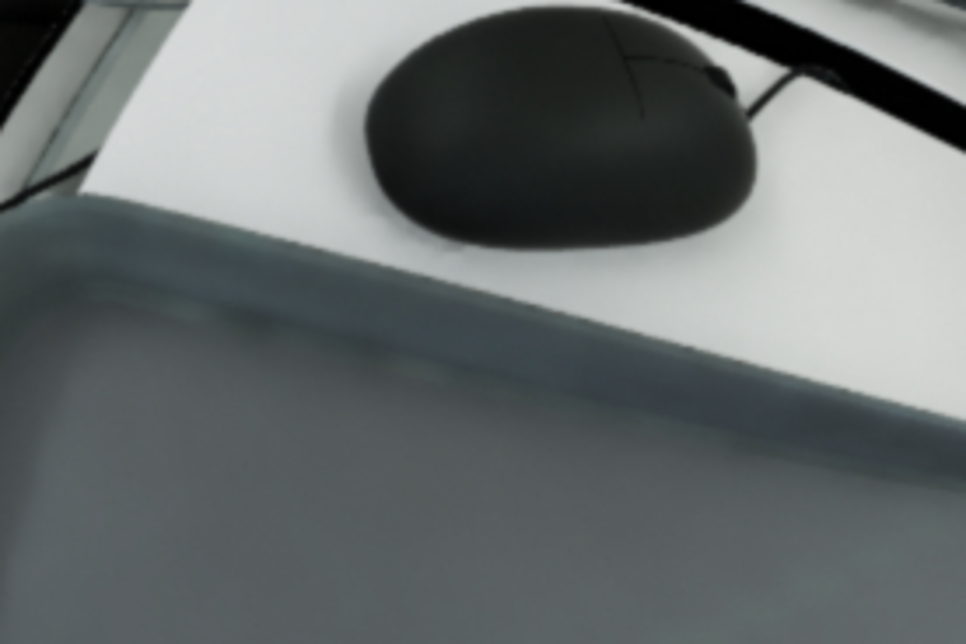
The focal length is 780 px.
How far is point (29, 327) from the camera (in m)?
0.138
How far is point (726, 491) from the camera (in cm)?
16.7
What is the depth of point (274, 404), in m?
0.147
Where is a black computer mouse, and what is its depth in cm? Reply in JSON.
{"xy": [561, 85], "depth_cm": 15.9}
